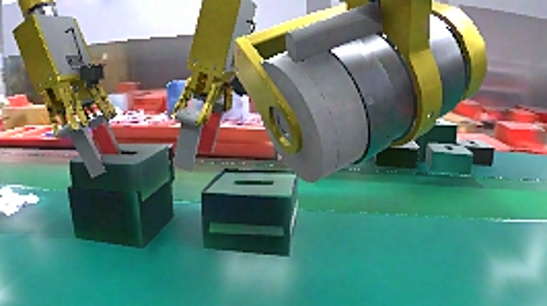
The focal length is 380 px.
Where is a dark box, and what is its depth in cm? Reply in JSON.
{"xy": [114, 224], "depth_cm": 46.9}
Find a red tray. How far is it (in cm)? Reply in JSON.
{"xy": [15, 138], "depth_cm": 113.8}
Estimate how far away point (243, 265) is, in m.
0.42
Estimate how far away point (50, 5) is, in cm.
43.5
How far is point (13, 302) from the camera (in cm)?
34.2
